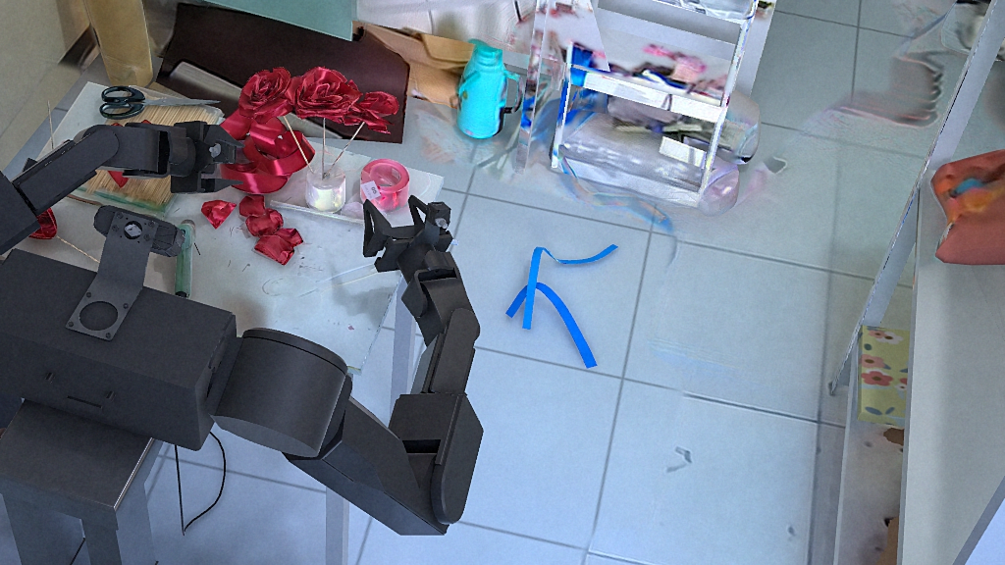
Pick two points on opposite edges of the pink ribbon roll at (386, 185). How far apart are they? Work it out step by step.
Physical size ≈ 7.5 cm
Edges: (360, 185), (409, 185)
Size in the image = 409 - 360 = 49 px
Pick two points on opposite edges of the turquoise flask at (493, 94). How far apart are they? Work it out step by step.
Physical size ≈ 13.7 cm
Edges: (460, 88), (521, 100)
Size in the image = √((521 - 460)² + (100 - 88)²) = 62 px
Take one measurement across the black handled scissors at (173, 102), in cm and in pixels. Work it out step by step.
Physical size ≈ 17.3 cm
Edges: (107, 102), (218, 102)
Size in the image = 218 - 107 = 111 px
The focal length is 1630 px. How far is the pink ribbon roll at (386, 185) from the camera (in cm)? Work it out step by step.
Depth = focal length · physical size / size in the image = 1630 · 7.5 / 49 = 249.5 cm
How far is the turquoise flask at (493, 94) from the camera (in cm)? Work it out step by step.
Depth = focal length · physical size / size in the image = 1630 · 13.7 / 62 = 360.2 cm
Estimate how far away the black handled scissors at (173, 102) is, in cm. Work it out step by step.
Depth = focal length · physical size / size in the image = 1630 · 17.3 / 111 = 254.0 cm
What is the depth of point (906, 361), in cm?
305.7
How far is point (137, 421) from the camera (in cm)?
176.1
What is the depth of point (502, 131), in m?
3.649
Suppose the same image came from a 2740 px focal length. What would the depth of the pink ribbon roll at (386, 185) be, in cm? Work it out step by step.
Depth = focal length · physical size / size in the image = 2740 · 7.5 / 49 = 419.4 cm
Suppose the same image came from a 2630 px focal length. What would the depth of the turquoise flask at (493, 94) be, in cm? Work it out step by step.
Depth = focal length · physical size / size in the image = 2630 · 13.7 / 62 = 581.1 cm
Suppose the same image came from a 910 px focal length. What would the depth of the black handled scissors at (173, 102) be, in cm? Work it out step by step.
Depth = focal length · physical size / size in the image = 910 · 17.3 / 111 = 141.8 cm
